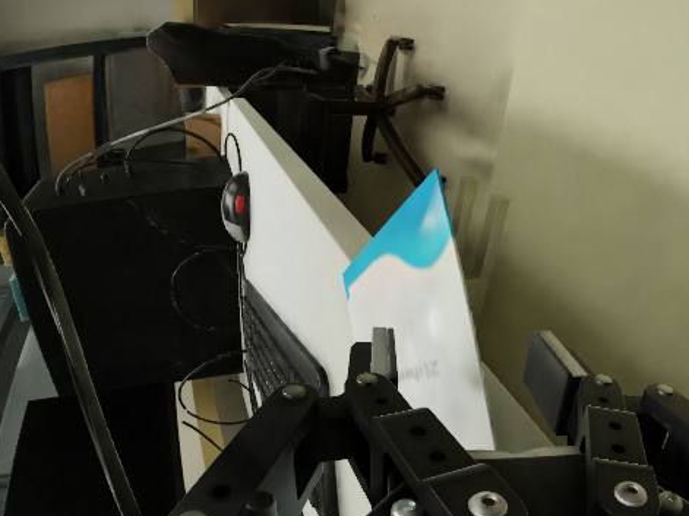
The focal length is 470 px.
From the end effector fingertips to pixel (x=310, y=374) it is 23.0 centimeters.
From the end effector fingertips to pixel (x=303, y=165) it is 35.3 centimeters.
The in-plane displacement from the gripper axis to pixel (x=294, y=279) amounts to 10.9 centimeters left and 4.8 centimeters down.
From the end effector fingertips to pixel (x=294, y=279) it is 29.2 centimeters.
